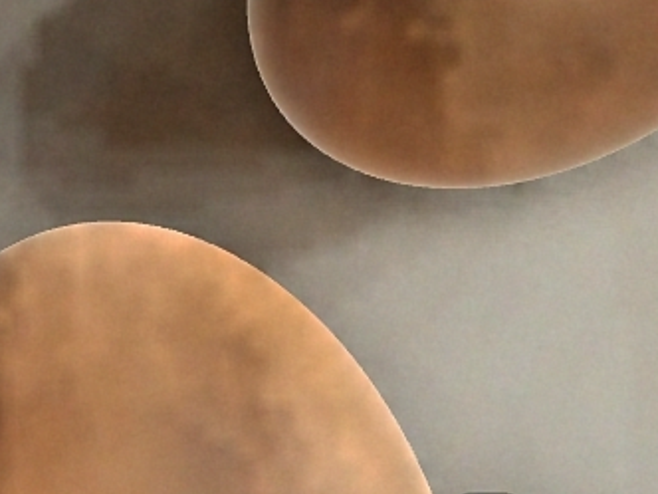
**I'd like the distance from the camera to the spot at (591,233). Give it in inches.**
Looks like 6.4 inches.

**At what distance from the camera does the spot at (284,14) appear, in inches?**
Depth: 5.0 inches.

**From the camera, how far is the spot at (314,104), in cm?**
Approximately 13.0 centimetres.

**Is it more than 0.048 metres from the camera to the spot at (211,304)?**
yes

